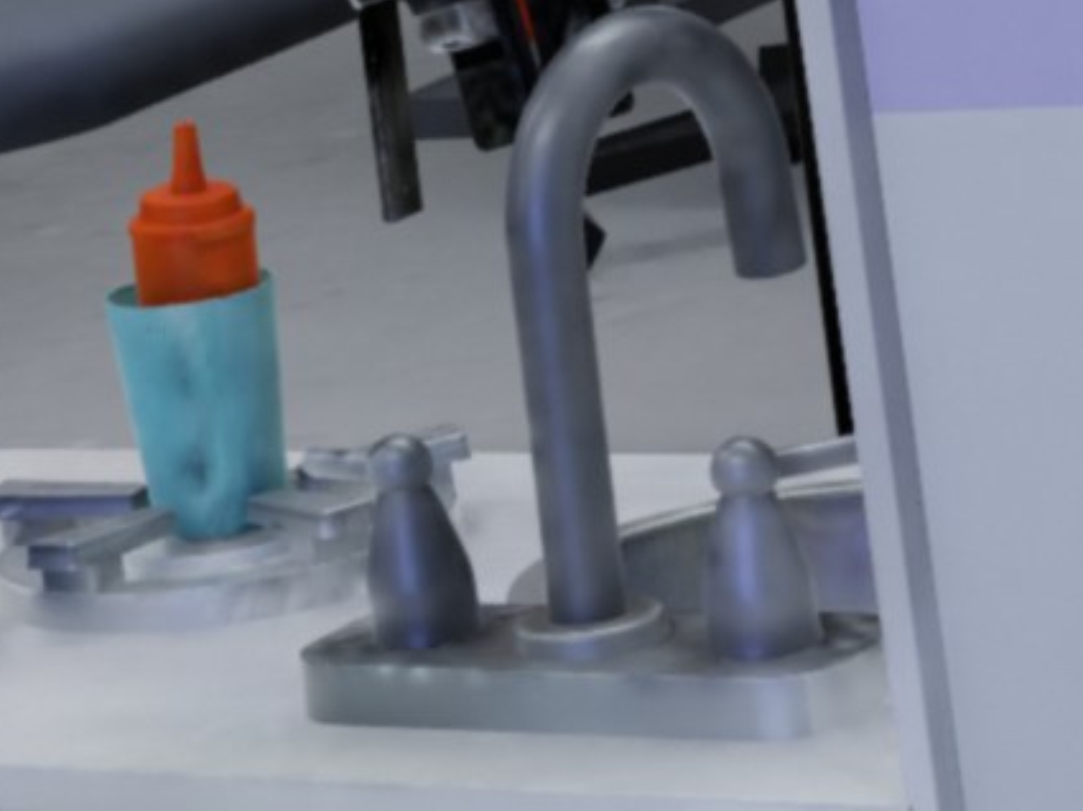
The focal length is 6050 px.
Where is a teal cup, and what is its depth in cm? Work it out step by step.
Location: (222, 386)
Edge pixels: (190, 303), (217, 538)
Size in the image = sqrt((217 - 190)**2 + (538 - 303)**2) = 237 px
Physical size ~ 6.8 cm
Depth = focal length * physical size / size in the image = 6050 * 6.8 / 237 = 173.6 cm
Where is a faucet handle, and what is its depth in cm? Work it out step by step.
Location: (411, 585)
Edge pixels: (363, 451), (435, 647)
Size in the image = sqrt((435 - 363)**2 + (647 - 451)**2) = 209 px
Physical size ~ 5.3 cm
Depth = focal length * physical size / size in the image = 6050 * 5.3 / 209 = 153.4 cm
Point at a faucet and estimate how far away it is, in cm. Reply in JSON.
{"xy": [577, 447], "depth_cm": 148.4}
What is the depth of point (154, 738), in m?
1.530
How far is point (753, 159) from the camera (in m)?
1.529
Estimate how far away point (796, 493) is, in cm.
167.3
